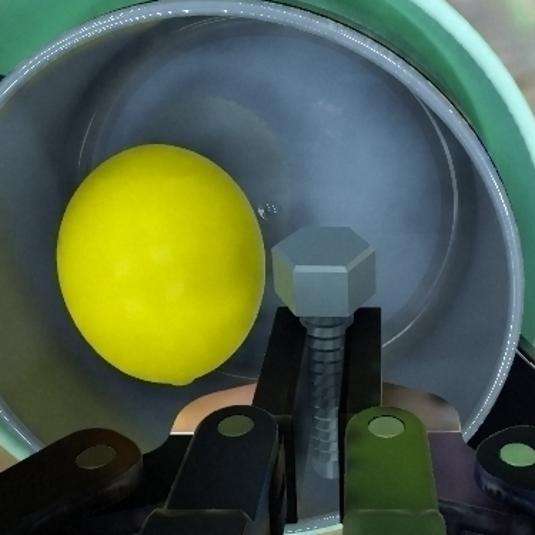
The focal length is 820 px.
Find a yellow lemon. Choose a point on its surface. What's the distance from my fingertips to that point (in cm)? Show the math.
Where the fingertips would meet: pixel (330, 350), depth ≈ 16.4 cm
Yellow lemon: pixel (157, 214), depth ≈ 18.2 cm
Forward = object depth - fingertip depth = 18.2 - 16.4 = 1.8 cm
Right of the fingertips ≈ -3.9 cm
Down from the fingertips ≈ -2.7 cm
Total distance = sqrt(forward^2 + right^2 + down^2) = sqrt(1.8^2 + (-3.9)^2 + (-2.7)^2) = 5.1 cm
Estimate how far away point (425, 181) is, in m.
0.222
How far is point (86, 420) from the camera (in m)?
0.204
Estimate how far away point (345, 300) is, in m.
0.142
